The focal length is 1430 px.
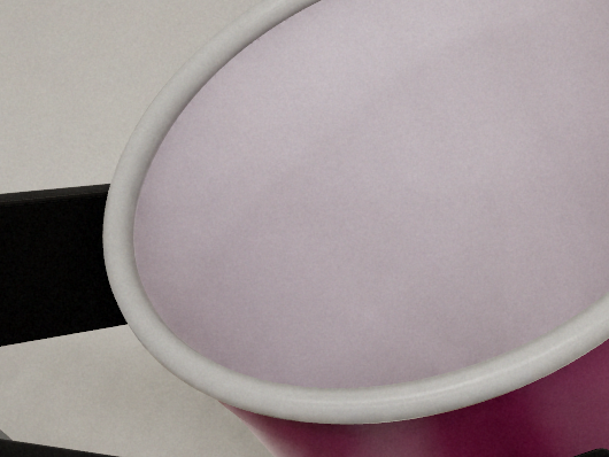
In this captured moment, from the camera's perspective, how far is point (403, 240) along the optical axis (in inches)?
10.00

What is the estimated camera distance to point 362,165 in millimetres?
243

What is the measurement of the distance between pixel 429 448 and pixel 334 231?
0.252ft

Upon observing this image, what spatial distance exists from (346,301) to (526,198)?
0.04 m

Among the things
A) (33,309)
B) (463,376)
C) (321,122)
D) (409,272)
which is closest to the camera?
(463,376)

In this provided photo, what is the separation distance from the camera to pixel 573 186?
24.3 cm

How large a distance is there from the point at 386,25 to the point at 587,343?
84 mm

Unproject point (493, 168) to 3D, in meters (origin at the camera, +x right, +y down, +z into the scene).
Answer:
(0.032, -0.010, 0.246)

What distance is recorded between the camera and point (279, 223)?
0.24 metres

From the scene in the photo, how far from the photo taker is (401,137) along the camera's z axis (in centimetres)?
24.2

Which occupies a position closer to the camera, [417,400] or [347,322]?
[417,400]

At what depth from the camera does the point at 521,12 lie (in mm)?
222

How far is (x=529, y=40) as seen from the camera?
8.85 inches

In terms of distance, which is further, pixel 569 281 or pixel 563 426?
pixel 569 281

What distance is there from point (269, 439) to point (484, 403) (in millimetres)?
37

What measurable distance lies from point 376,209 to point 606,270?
0.138 feet

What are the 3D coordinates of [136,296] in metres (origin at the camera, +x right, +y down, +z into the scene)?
(-0.022, 0.009, 0.188)

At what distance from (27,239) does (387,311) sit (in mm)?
80

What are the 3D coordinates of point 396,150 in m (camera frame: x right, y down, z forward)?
(0.016, -0.013, 0.243)

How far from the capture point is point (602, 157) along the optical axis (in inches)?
9.19

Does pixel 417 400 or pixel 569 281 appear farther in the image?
pixel 569 281

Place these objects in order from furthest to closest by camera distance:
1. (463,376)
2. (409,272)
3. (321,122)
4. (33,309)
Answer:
1. (409,272)
2. (321,122)
3. (33,309)
4. (463,376)

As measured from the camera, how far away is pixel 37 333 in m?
0.21
